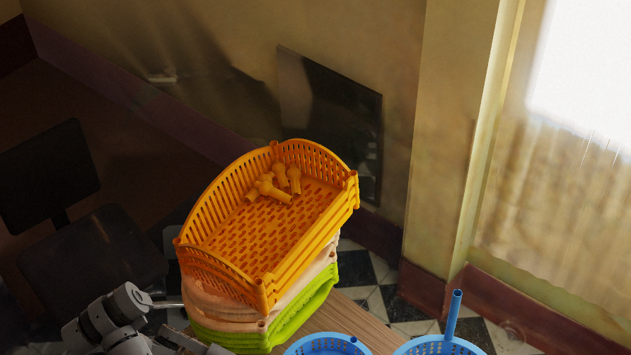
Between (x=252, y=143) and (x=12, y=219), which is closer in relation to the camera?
(x=12, y=219)

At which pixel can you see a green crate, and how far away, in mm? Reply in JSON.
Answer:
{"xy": [290, 312], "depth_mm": 2250}

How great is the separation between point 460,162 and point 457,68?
36.2 cm

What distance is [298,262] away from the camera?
80.17 inches

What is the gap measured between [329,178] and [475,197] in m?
0.734

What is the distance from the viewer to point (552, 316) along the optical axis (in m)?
2.932

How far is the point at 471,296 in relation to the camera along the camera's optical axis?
3174mm

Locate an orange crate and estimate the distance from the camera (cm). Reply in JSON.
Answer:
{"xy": [319, 182], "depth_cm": 224.9}

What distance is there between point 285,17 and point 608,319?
1527mm

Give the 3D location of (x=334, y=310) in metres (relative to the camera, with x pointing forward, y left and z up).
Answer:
(2.422, -0.059, -0.403)

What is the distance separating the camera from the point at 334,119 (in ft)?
9.711

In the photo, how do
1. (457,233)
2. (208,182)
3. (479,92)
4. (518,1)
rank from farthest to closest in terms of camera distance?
(208,182) > (457,233) > (479,92) > (518,1)

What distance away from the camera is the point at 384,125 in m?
2.828

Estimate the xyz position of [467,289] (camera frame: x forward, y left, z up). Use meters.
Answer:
(3.158, -0.600, -0.441)

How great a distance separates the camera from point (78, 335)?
61.21 inches

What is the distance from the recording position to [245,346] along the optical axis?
2.209 m

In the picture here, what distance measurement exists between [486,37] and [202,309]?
1050 millimetres

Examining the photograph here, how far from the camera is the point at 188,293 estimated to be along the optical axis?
6.970 feet

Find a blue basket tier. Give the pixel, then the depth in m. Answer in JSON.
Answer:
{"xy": [308, 351], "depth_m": 2.313}

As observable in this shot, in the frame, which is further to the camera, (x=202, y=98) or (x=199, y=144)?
(x=199, y=144)
